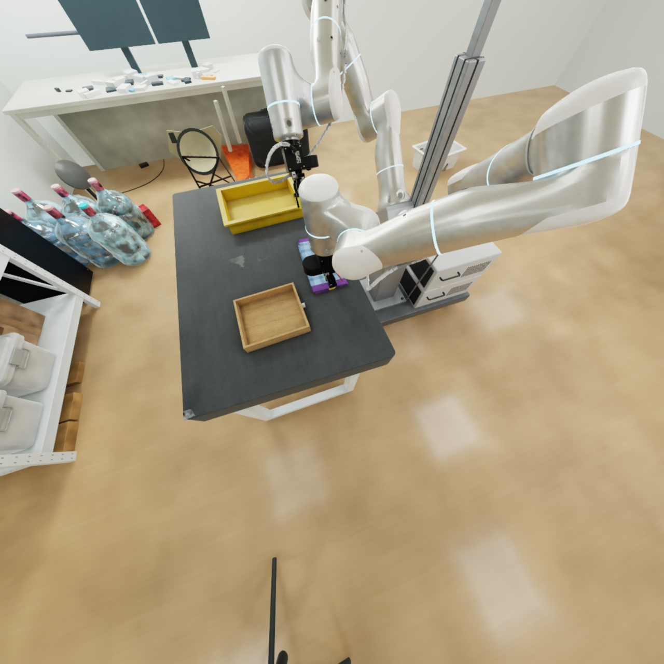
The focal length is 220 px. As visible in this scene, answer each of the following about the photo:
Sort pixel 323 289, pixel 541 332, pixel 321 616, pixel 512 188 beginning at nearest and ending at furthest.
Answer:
pixel 512 188 < pixel 323 289 < pixel 321 616 < pixel 541 332

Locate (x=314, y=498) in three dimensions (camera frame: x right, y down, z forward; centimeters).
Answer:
(-9.9, 91.9, 119.2)

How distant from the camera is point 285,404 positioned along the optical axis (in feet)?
4.633

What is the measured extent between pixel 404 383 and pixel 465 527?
0.784m

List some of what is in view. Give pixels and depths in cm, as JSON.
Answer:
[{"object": "box", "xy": [284, 313], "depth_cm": 82.6}]

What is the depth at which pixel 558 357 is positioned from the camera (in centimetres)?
153.8

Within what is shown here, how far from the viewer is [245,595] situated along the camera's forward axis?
1030mm

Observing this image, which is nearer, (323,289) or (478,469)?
(323,289)

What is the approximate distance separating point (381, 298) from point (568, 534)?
160.4cm

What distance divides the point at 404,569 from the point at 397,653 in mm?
277

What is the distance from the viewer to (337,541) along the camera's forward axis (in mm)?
1112

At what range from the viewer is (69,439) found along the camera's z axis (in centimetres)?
129.7

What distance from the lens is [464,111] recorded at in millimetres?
707

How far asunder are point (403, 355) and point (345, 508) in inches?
38.51

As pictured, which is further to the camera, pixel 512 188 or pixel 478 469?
pixel 478 469

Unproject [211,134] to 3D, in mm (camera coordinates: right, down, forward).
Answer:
(-936, -1535, 1678)

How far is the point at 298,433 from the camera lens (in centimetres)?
133.5

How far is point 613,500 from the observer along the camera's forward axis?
3.861 feet
